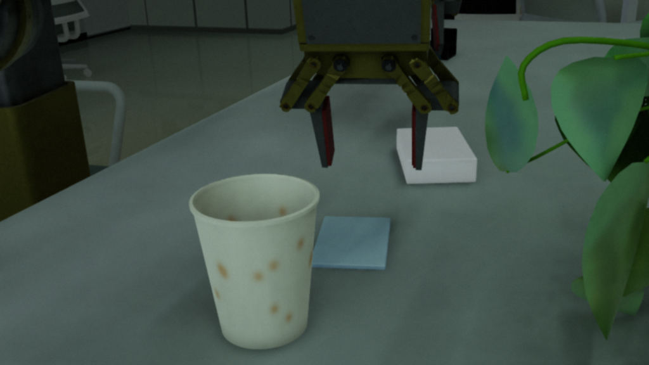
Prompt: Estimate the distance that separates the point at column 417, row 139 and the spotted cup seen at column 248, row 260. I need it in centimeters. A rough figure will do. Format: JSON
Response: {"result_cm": 21}

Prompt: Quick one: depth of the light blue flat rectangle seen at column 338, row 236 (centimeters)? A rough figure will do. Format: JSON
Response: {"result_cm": 53}

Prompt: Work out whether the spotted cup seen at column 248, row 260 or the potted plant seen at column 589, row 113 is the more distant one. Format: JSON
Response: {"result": "spotted cup"}

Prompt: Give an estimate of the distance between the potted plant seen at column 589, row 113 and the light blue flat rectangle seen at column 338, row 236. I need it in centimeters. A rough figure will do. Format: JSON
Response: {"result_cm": 27}

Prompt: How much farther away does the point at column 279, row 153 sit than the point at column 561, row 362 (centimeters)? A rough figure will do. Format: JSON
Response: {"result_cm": 36}

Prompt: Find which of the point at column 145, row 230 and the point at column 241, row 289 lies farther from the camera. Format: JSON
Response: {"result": "point at column 145, row 230"}

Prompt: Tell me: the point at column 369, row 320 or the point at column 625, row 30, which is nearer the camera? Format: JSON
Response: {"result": "point at column 369, row 320"}

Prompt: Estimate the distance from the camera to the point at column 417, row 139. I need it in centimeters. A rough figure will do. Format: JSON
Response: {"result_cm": 52}

